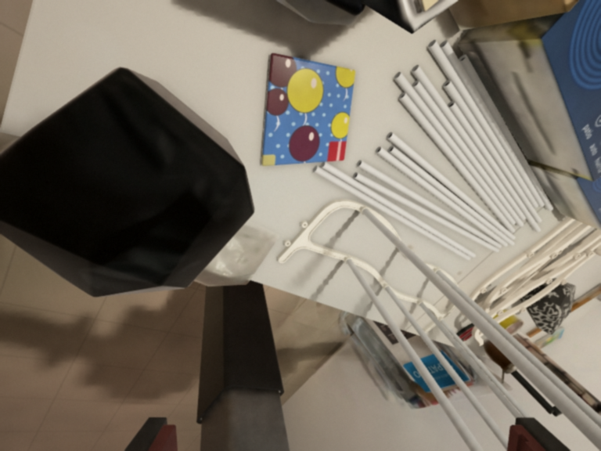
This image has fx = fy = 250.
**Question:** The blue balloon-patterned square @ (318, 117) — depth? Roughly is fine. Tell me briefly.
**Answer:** The blue balloon-patterned square @ (318, 117) sits 35 cm from the camera.

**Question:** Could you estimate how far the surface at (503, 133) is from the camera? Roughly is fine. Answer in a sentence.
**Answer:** In this image, the depth of the surface at (503, 133) is roughly 45 cm.

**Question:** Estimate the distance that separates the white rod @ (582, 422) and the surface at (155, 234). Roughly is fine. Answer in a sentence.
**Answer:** The segment joining the white rod @ (582, 422) and the surface at (155, 234) has a length of 34 cm.

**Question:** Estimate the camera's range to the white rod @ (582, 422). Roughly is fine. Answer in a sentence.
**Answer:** The distance between the camera and the white rod @ (582, 422) comes out to 17 cm.

